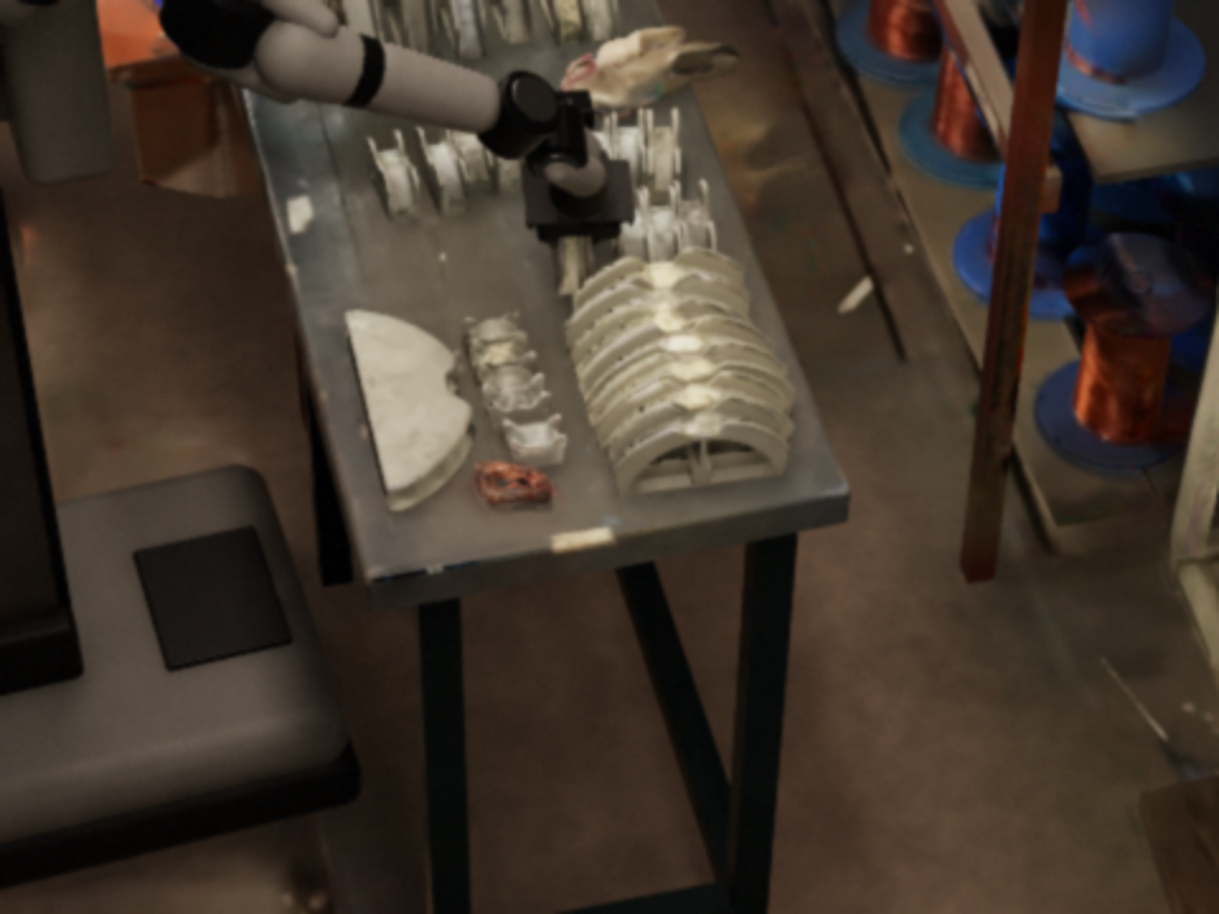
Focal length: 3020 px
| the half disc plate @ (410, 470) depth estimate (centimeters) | 270 |
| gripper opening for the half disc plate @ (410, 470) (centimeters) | 9 |
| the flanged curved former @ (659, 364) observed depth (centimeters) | 277 |
